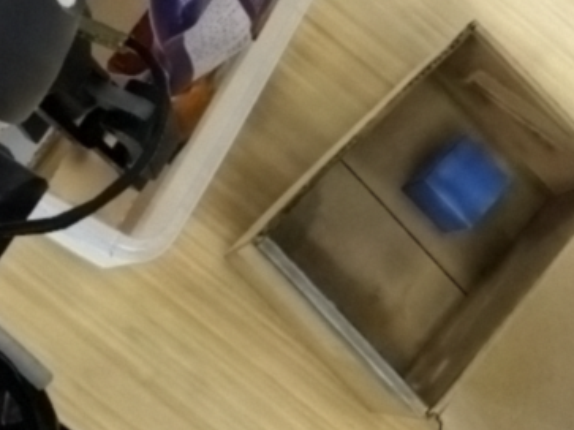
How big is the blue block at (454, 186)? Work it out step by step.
Actual span ~ 6.7 cm
Edge pixels: (427, 215), (486, 155)
Span in the image = sqrt((486 - 427)**2 + (215 - 155)**2) = 84 px
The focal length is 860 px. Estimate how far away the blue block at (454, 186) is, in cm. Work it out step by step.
Depth = focal length * actual span / span in the image = 860 * 6.7 / 84 = 68.6 cm
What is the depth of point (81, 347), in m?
0.593
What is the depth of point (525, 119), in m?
0.648
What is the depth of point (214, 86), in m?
0.631
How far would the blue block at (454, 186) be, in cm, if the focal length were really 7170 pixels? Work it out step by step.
Depth = focal length * actual span / span in the image = 7170 * 6.7 / 84 = 571.9 cm
